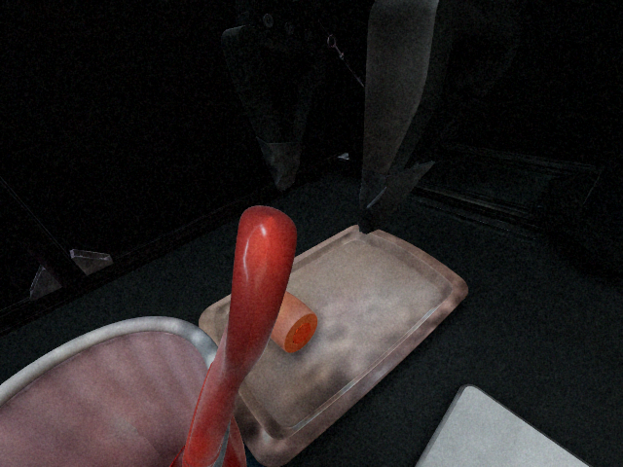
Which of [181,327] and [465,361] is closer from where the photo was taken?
[181,327]

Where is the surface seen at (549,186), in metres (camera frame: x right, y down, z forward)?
(0.297, -0.059, 0.327)

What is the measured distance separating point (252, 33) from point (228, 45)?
0.045 ft

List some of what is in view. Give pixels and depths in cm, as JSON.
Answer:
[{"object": "red utensil", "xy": [270, 253], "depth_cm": 3.6}]

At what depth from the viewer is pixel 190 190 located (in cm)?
37.2

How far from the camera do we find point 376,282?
0.266 metres

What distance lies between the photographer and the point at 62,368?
0.113 metres

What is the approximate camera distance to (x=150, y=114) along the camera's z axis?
308 mm

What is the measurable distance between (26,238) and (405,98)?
0.360 metres

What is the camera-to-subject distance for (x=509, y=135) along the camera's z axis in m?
0.473

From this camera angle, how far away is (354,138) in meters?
0.573

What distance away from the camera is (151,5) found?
0.274 meters

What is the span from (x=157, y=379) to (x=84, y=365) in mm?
32

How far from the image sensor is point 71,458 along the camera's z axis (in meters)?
0.118

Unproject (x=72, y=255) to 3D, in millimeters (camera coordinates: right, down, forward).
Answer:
(-267, 24, 293)

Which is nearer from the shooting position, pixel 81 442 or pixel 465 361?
pixel 81 442

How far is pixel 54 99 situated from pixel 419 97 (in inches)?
13.59

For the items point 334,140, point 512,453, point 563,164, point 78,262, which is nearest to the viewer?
point 512,453
